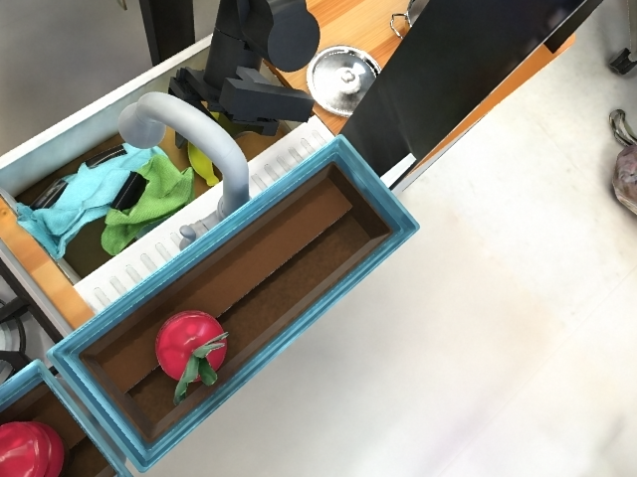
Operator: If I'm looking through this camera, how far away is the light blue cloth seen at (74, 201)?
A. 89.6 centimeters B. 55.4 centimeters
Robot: B
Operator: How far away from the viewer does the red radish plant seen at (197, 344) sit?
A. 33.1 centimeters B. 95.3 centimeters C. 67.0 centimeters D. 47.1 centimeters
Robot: A
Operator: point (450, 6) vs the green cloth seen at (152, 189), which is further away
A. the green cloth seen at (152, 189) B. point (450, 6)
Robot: A
